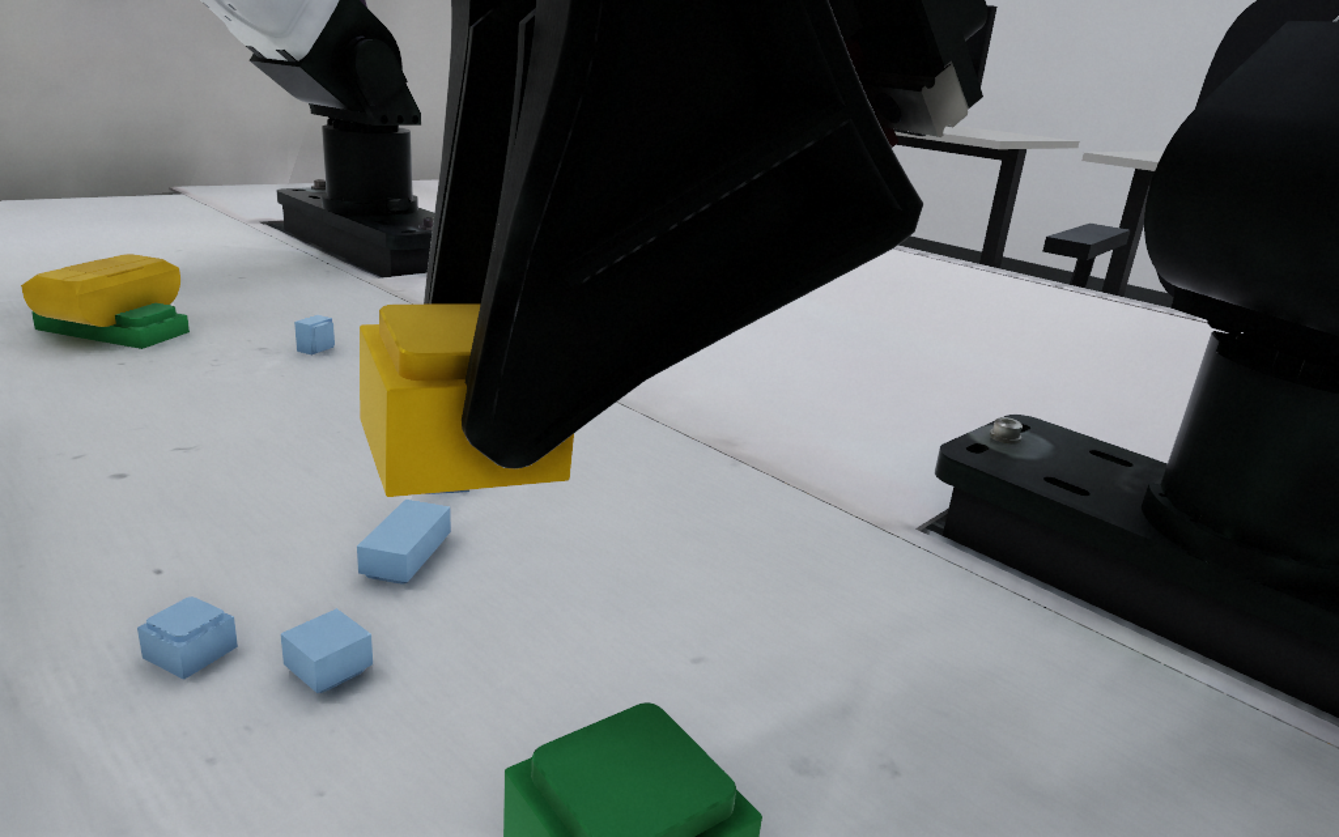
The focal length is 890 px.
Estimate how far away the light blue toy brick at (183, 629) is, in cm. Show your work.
Physical span ≈ 1.9 cm
Edges: (169, 606), (206, 666)
Apparent span = √((206 − 169)² + (666 − 606)²) = 70 px
Depth = focal length × physical span ÷ apparent span = 890 × 1.9 ÷ 70 = 24.2 cm
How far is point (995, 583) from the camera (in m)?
0.30
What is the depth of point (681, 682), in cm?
23.7
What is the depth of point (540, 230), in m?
0.13
